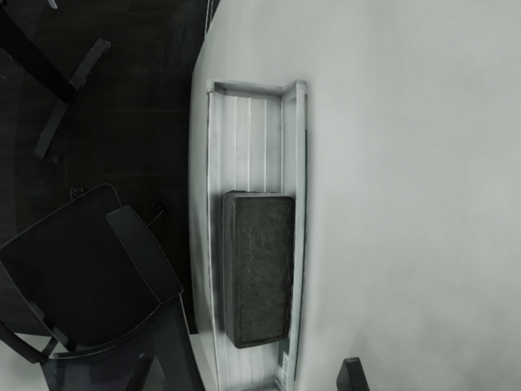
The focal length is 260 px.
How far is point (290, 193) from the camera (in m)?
0.21
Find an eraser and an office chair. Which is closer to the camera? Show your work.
Eraser: pixel (258, 213), depth ≈ 18.5 cm
Office chair: pixel (114, 267), depth ≈ 72.3 cm
Depths: 18.5 < 72.3
Closer: eraser
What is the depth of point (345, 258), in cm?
15.3
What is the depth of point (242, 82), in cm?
19.1
